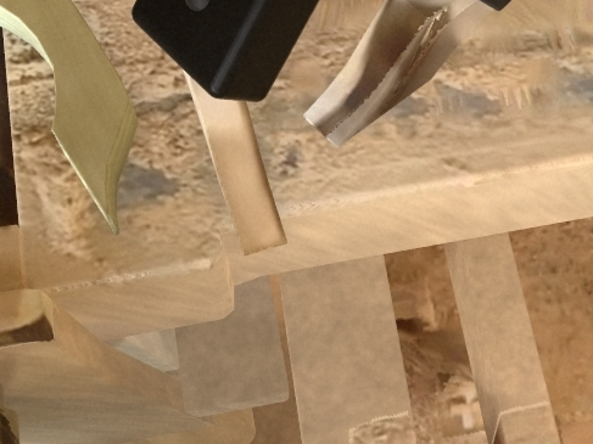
Depth-wise, which is further back, pixel (238, 69) or pixel (457, 38)? Reply in plain English. It's pixel (457, 38).
Estimate how far from the lens pixel (480, 267) is. In centimetres, please. Reply in plain English. Pixel (480, 267) sits about 63.3 cm away.
between pixel (292, 288) and pixel (66, 54) which is further from camera
Reply in plain English. The more distant is pixel (292, 288).
Which object, pixel (287, 432) or pixel (499, 394), has more distance to the camera? Reply in plain English. Pixel (287, 432), I'd say.
